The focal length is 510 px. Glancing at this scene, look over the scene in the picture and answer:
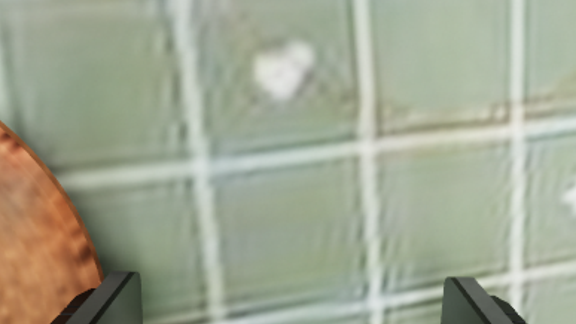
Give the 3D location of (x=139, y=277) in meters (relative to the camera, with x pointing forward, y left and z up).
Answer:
(0.142, 0.041, -0.032)

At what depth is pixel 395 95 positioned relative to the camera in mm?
151

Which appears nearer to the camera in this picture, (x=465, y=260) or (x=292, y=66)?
(x=292, y=66)

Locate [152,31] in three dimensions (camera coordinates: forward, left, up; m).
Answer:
(0.134, 0.035, 0.034)

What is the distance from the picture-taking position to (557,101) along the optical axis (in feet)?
0.531

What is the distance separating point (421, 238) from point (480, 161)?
0.030 metres

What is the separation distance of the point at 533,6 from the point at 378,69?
51 millimetres

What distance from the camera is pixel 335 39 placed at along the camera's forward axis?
0.144 meters

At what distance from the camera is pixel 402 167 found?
0.510 feet

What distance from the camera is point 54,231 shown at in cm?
13.3

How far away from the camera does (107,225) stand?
14.1 cm

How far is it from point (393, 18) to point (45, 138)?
0.100 meters

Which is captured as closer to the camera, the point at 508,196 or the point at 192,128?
the point at 192,128

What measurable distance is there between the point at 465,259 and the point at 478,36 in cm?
7.0

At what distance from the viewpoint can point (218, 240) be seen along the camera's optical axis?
14.8cm

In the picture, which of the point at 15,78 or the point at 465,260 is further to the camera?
the point at 465,260

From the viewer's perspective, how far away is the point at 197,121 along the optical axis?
14.1cm

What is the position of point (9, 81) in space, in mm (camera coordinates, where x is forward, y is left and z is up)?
(130, 70, 20)

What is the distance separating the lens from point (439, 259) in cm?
16.4

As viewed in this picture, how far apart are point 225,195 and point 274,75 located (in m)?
0.037

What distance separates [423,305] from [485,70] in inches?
3.02
